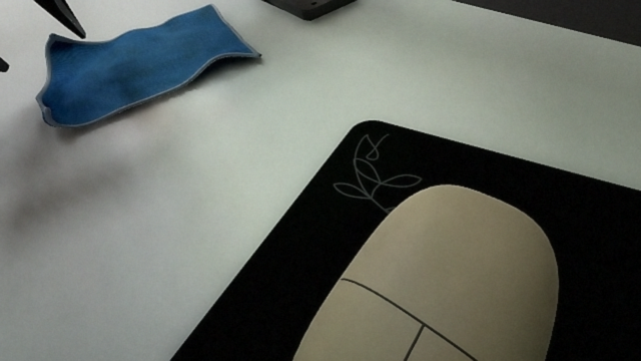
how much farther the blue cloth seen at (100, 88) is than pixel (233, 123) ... 5.4 cm
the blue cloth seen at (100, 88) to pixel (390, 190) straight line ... 26.3 cm
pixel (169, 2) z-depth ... 38.8 cm
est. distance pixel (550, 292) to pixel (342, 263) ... 6.7 cm
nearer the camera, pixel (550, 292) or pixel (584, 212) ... Pixel (550, 292)
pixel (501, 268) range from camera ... 7.8 cm
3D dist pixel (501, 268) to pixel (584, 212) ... 7.2 cm
